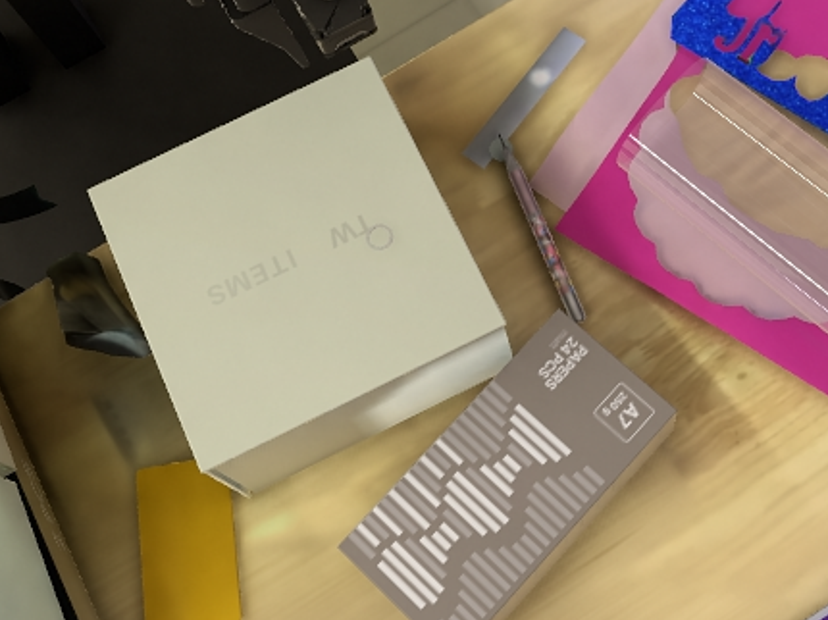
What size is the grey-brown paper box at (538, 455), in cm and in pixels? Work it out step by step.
Real size ≈ 18.9 cm
Opposite edges: (398, 608), (623, 365)
Size in the image = √((623 - 398)² + (608 - 365)²) = 331 px
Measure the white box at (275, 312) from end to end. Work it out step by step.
Real size ≈ 21.1 cm
Opposite edges: (190, 140), (343, 450)
Size in the image = √((343 - 190)² + (450 - 140)²) = 346 px
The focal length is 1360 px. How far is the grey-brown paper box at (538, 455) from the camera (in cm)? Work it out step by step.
Distance from the camera = focal length × real size / size in the image = 1360 × 18.9 / 331 = 77.7 cm
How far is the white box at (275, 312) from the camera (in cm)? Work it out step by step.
Distance from the camera = focal length × real size / size in the image = 1360 × 21.1 / 346 = 82.9 cm
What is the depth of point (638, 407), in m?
0.790
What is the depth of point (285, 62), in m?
1.478
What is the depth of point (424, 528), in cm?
78.0
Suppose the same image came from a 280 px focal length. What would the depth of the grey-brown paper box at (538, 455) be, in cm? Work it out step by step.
Distance from the camera = focal length × real size / size in the image = 280 × 18.9 / 331 = 16.0 cm
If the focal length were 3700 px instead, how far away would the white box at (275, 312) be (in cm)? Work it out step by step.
Distance from the camera = focal length × real size / size in the image = 3700 × 21.1 / 346 = 225.6 cm
